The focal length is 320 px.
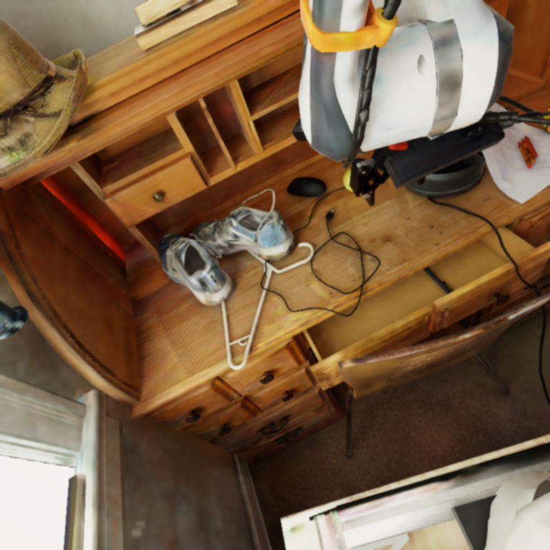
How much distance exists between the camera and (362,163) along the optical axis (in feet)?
1.59

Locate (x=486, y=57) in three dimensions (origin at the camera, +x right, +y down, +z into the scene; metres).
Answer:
(0.165, -0.169, 0.250)

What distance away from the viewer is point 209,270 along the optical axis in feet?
2.16

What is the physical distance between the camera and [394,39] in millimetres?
263

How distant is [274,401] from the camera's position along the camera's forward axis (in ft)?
2.76

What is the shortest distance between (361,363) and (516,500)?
0.728ft

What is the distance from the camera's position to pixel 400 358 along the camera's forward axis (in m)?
0.49

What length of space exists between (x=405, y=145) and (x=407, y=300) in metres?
0.40

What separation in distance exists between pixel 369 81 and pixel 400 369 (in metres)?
0.51

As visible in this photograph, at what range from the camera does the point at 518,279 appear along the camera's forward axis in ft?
2.07

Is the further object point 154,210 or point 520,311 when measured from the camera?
point 154,210

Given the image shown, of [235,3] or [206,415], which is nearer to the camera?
[235,3]

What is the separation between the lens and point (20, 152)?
0.49 metres

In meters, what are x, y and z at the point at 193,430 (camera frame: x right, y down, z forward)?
(-0.198, 0.378, 0.783)

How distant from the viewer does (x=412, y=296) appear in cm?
72.5

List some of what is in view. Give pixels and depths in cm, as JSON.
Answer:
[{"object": "small drawer", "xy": [145, 198], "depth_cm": 69.7}, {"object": "wooden chair", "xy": [364, 371], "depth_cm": 55.1}, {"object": "grey blue sneaker", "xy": [187, 263], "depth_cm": 79.5}]
